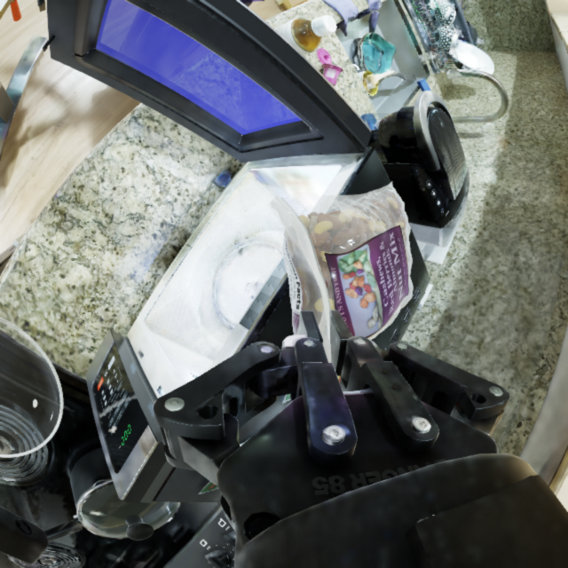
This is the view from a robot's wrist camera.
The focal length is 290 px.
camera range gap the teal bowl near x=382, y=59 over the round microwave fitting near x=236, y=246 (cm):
35
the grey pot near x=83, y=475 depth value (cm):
33
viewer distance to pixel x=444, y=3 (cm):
64
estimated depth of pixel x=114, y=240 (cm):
41
